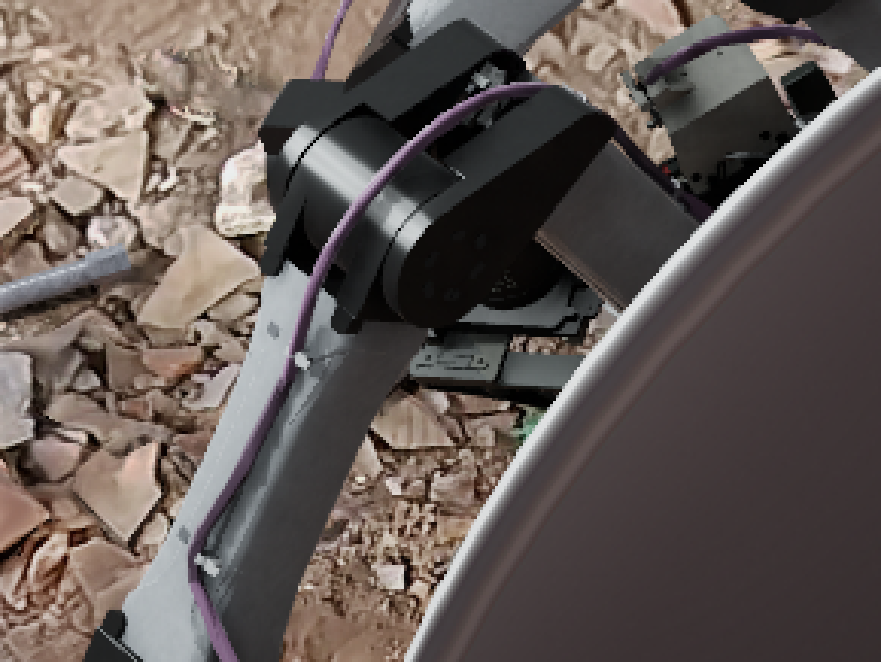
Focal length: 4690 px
[request] Check whether the beige shard at (119, 484) measures more than 0.03 m from side to side. Yes or no?
[reply] Yes
[request] Quick one: depth of the short grey metal pipe at (80, 274) (m)? Leave out the unit.
[reply] 2.62
